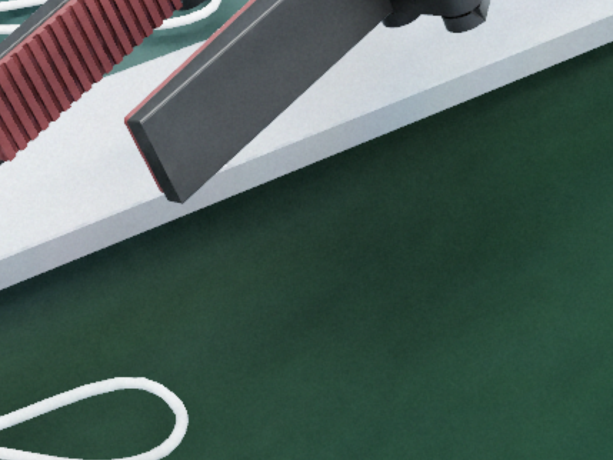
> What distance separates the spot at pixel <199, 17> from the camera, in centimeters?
53.4 cm.
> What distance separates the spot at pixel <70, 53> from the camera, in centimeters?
40.5 cm.
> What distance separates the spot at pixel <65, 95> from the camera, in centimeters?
40.6 cm.
